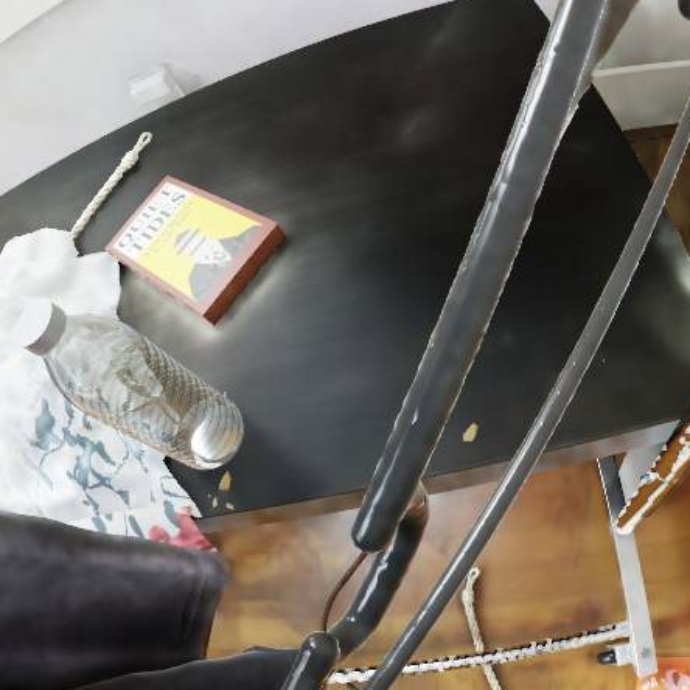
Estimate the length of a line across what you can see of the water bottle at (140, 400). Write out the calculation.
True size ≈ 5.8 cm
Edge pixels: (123, 433), (167, 354)
Apparent size = √((167 - 123)² + (433 - 354)²) = 90 px
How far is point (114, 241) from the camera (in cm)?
57.0
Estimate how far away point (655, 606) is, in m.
0.663
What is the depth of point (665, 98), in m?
0.864
